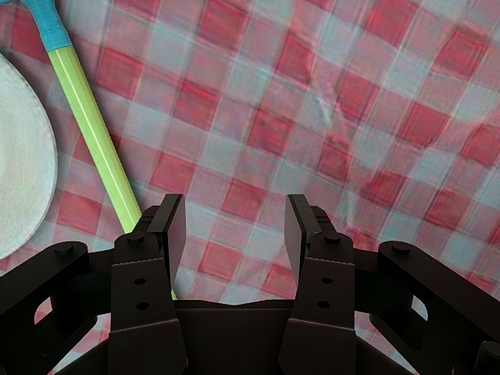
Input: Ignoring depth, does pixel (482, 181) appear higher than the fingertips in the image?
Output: Yes.
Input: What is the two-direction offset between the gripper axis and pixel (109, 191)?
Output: Left: 98mm, down: 41mm.
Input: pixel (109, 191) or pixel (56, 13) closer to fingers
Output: Pixel (109, 191).
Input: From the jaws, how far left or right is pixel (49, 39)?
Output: Left: 127mm.
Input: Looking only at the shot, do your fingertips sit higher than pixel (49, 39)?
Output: No.
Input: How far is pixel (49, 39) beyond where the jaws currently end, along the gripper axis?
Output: 149mm.
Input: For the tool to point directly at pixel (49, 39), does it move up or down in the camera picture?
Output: Up.
